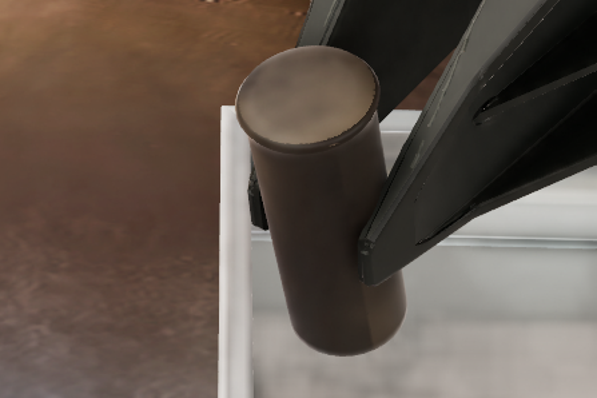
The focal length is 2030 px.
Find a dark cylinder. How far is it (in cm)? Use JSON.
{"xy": [319, 230], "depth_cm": 36.9}
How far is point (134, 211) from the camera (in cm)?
59.1
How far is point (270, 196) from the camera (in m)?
0.37
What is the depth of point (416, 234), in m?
0.38
